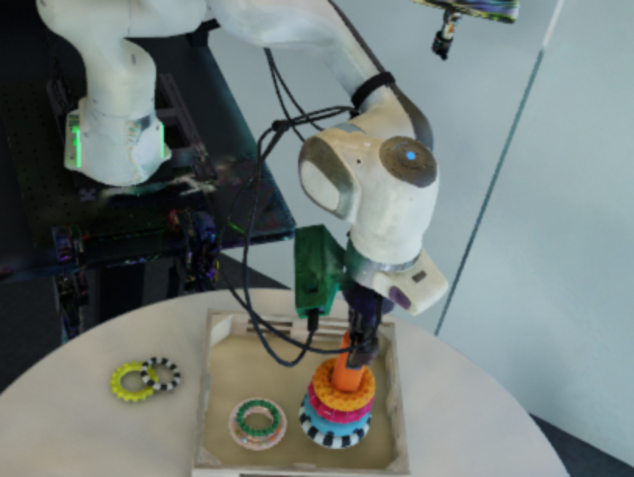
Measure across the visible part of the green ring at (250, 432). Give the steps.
True size: about 6.2 cm
Opposite edges: (237, 423), (279, 413)
Size in pixels = sqrt((279 - 237)^2 + (423 - 413)^2) = 43 px
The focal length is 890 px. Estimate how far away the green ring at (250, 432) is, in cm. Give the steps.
Distance = focal length * true size / size in pixels = 890 * 6.2 / 43 = 128.3 cm
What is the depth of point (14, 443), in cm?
121.8
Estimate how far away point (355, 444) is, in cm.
133.8
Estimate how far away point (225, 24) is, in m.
1.054
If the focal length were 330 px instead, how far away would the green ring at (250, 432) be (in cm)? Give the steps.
Distance = focal length * true size / size in pixels = 330 * 6.2 / 43 = 47.6 cm
